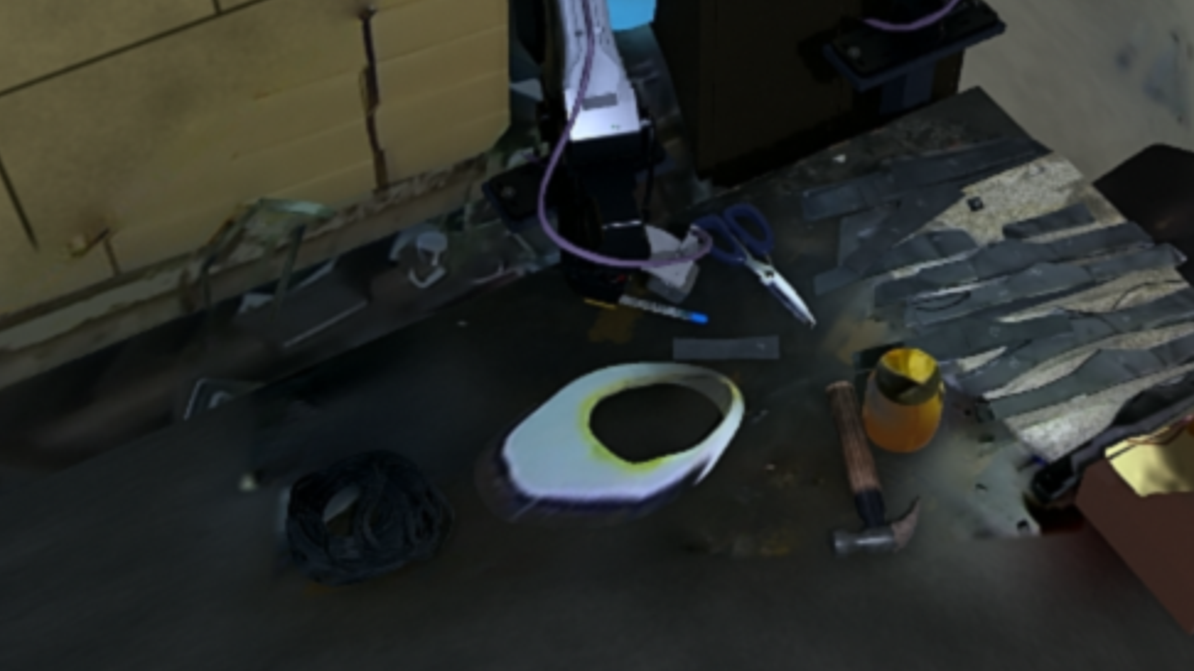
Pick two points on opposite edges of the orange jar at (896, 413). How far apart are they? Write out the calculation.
True size ≈ 7.4 cm
Opposite edges: (862, 408), (938, 421)
Size in the image = √((938 - 862)² + (421 - 408)²) = 77 px
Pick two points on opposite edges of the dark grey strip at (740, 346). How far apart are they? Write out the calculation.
True size ≈ 11.0 cm
Opposite edges: (673, 346), (778, 346)
Size in the image = 778 - 673 = 105 px
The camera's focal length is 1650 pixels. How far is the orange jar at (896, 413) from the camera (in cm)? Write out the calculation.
Depth = focal length × true size / size in the image = 1650 × 7.4 / 77 = 158.6 cm
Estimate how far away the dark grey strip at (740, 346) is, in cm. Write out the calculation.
Depth = focal length × true size / size in the image = 1650 × 11.0 / 105 = 172.9 cm
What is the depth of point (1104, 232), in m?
1.792
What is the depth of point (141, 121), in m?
2.002
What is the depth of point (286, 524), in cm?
162.8
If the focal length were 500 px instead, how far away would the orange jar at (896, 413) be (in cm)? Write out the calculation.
Depth = focal length × true size / size in the image = 500 × 7.4 / 77 = 48.1 cm
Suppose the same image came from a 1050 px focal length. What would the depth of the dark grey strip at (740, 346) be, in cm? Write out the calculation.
Depth = focal length × true size / size in the image = 1050 × 11.0 / 105 = 110.0 cm
